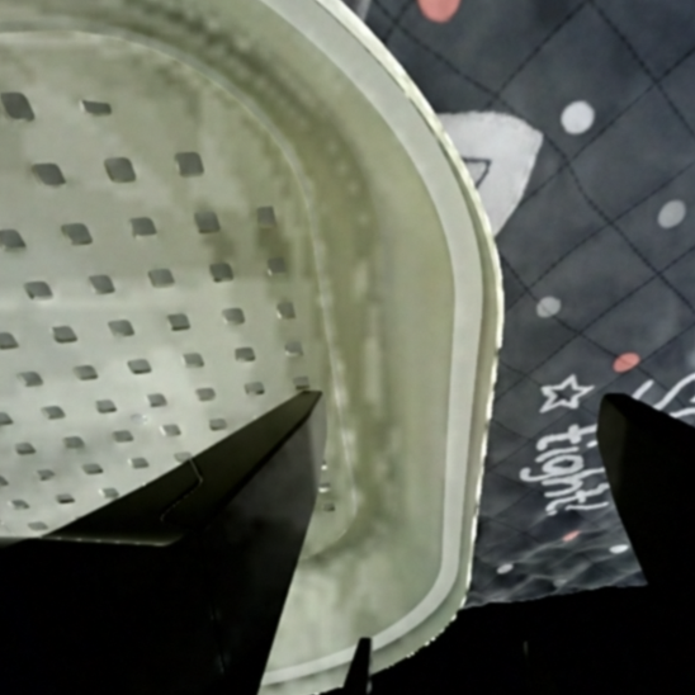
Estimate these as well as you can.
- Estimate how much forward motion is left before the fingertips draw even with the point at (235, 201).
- 47 millimeters
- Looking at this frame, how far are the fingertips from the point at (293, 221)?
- 72 millimeters
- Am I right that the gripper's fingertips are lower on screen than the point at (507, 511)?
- no
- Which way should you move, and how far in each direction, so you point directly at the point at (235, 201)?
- left 56 millimeters / up 35 millimeters
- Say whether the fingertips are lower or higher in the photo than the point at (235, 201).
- lower
